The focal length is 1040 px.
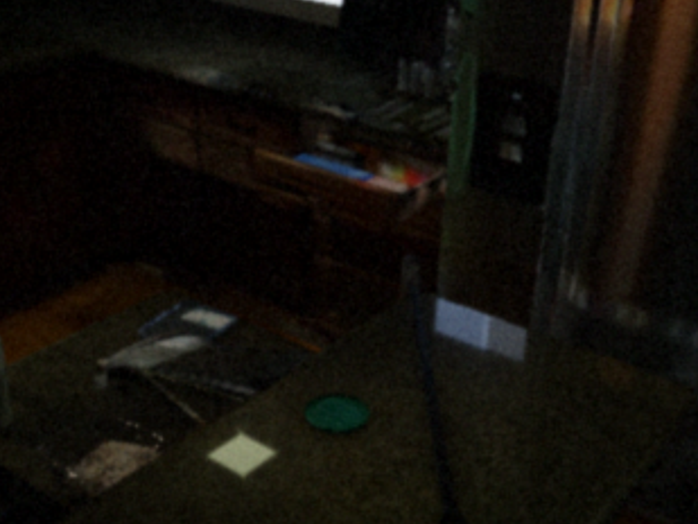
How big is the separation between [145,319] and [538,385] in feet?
2.629

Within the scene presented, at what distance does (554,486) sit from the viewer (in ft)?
4.084

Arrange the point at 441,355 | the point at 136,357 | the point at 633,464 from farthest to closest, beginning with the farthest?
1. the point at 136,357
2. the point at 441,355
3. the point at 633,464

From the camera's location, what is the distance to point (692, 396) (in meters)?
1.437

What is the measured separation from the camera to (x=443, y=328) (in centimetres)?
158.2

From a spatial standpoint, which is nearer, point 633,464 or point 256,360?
point 633,464

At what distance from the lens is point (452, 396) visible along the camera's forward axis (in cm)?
141.4

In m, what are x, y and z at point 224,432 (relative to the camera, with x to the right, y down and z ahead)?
(-0.159, 0.219, 1.318)

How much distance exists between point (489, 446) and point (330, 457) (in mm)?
204

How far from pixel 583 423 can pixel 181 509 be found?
541mm

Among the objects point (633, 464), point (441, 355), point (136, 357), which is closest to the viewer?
point (633, 464)

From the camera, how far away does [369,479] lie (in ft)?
4.076

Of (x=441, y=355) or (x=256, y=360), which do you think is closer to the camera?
(x=441, y=355)

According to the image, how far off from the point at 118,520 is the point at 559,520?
1.655 feet

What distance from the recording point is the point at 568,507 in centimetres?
121.2

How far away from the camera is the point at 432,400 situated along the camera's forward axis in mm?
1373

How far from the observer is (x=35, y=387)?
5.586 ft

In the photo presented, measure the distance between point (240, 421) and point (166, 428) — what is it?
31.3 centimetres

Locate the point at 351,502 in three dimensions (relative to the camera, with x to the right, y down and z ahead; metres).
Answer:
(0.003, 0.282, 1.203)

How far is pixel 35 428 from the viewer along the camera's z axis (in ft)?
5.250

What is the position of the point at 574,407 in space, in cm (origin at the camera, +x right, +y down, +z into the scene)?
(30.5, 19.7, 140.1)

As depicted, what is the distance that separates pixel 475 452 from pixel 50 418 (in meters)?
0.711

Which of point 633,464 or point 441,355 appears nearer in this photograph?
point 633,464
